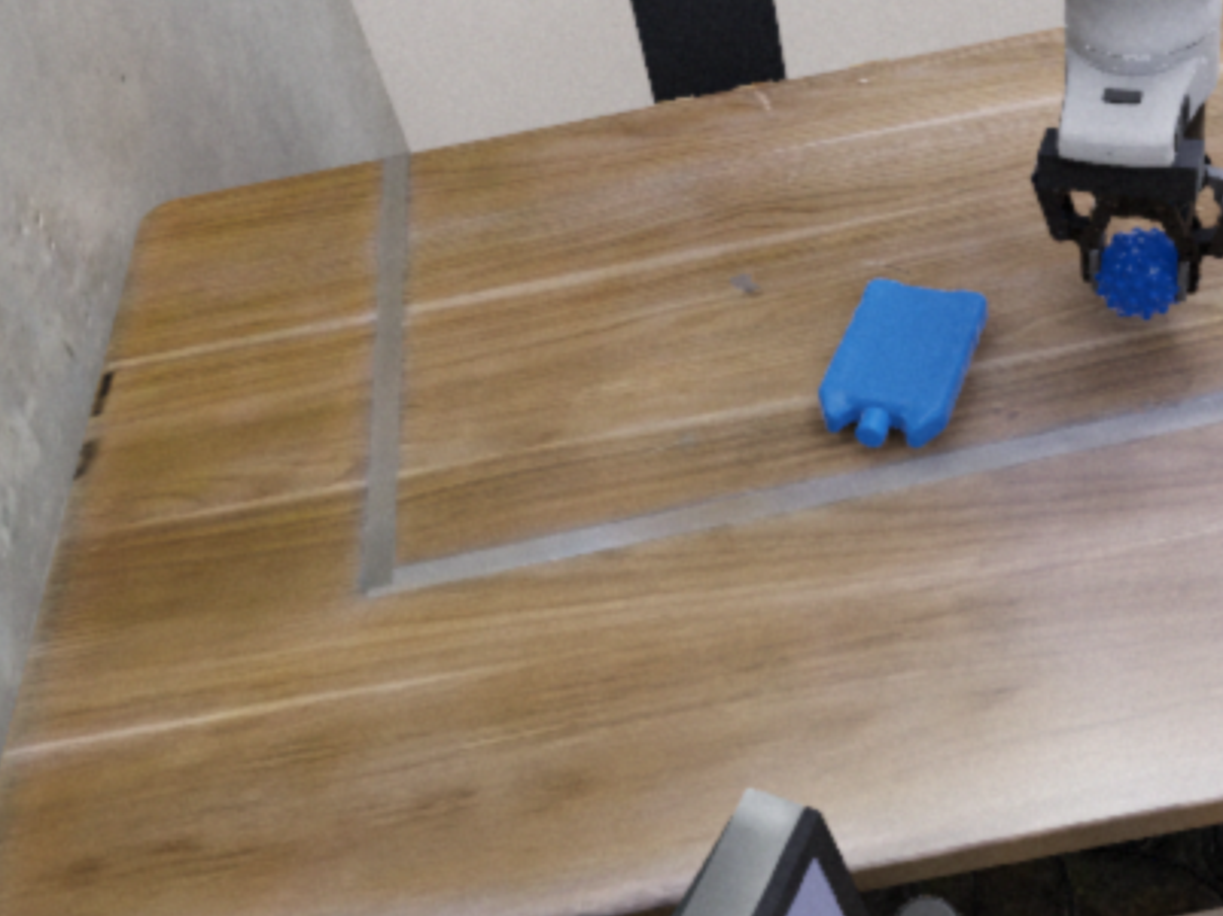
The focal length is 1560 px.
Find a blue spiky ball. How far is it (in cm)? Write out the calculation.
Pixel: (1148, 293)
Edges: (1137, 228), (1137, 316)
Span in the image = 316 - 228 = 88 px
Real span ~ 5.8 cm
Depth = focal length * real span / span in the image = 1560 * 5.8 / 88 = 102.8 cm
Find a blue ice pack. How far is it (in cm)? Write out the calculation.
Pixel: (926, 351)
Edges: (843, 339), (961, 384)
Span in the image = sqrt((961 - 843)**2 + (384 - 339)**2) = 126 px
Real span ~ 8.9 cm
Depth = focal length * real span / span in the image = 1560 * 8.9 / 126 = 110.2 cm
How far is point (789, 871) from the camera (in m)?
0.426
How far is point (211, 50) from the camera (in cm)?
158.7
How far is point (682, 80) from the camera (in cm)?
160.0
